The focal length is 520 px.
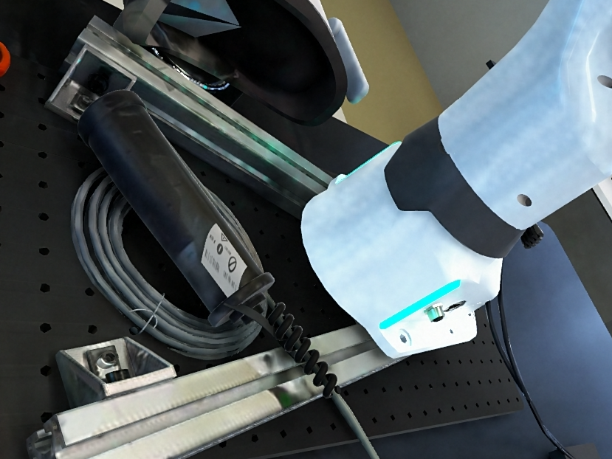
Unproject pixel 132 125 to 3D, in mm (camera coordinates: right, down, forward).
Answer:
(-115, -70, 367)

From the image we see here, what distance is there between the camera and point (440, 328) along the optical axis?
0.469m

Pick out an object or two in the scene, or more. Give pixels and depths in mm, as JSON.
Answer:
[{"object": "headset", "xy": [183, 10], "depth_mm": 425}, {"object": "enabling switch", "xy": [184, 218], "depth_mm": 354}]

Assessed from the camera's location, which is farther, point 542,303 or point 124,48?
point 542,303

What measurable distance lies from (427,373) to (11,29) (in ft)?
1.551

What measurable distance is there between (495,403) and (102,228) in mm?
461

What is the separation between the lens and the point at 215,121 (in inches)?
17.82

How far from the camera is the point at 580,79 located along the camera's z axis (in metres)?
0.296

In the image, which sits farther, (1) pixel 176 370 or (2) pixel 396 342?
(2) pixel 396 342

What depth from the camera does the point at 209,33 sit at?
0.473m

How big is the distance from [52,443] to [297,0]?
1.191 ft

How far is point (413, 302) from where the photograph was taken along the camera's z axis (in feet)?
1.281

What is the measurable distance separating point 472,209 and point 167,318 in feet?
0.710

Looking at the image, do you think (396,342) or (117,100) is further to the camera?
(396,342)

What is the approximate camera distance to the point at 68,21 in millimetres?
483

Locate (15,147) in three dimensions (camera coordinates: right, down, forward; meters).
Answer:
(-0.186, -0.053, 0.365)

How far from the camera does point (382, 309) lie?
0.401 metres

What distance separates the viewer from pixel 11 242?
1.072 feet
